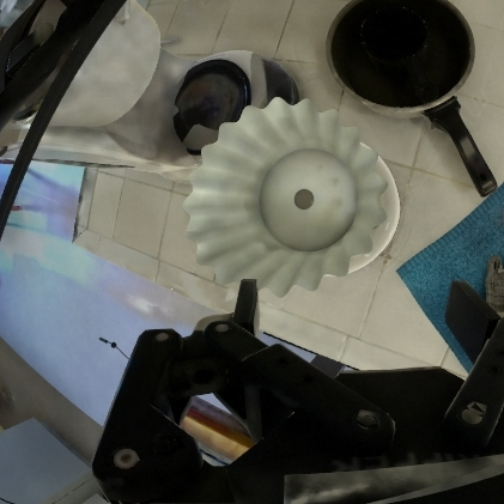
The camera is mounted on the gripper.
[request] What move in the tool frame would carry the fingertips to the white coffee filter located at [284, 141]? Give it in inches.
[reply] 1.4 to the left, 2.3 up, 6.3 forward
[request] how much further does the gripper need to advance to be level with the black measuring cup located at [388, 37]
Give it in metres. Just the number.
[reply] 0.330
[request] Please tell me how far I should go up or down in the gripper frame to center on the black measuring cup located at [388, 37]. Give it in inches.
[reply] 7.7 up
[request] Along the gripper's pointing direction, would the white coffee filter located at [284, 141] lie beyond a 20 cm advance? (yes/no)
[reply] no
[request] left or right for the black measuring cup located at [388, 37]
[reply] right
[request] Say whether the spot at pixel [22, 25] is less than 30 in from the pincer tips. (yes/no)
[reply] yes
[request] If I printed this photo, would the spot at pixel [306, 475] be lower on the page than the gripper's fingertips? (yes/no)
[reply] yes
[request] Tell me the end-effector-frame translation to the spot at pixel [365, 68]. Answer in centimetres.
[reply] 6.5 to the right, 14.9 up, 33.1 forward
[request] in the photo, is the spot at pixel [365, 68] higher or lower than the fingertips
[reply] higher
